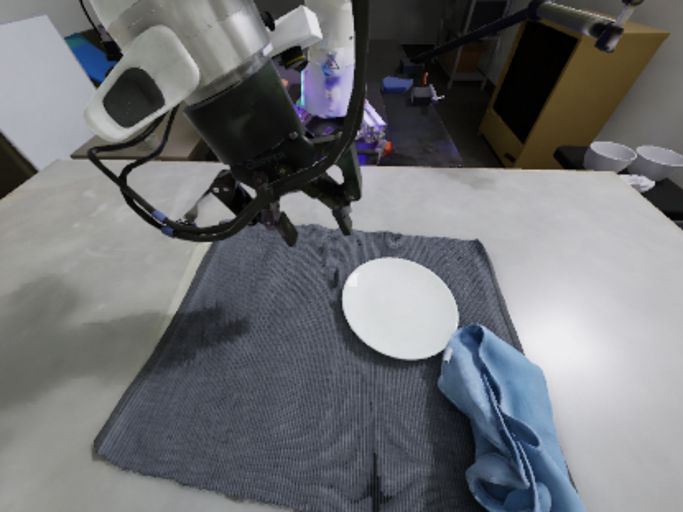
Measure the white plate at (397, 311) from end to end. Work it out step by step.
Physical span ≈ 13.9 cm
Opposite edges: (342, 308), (457, 308)
Span in pixels = 457 − 342 = 115 px
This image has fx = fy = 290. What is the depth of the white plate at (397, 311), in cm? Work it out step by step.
Distance = focal length × physical span ÷ span in pixels = 290 × 13.9 ÷ 115 = 35.1 cm
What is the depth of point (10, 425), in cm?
28.7
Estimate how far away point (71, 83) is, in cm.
150.7
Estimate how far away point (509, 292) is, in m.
0.379
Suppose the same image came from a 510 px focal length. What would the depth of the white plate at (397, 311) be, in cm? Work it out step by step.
Distance = focal length × physical span ÷ span in pixels = 510 × 13.9 ÷ 115 = 61.6 cm
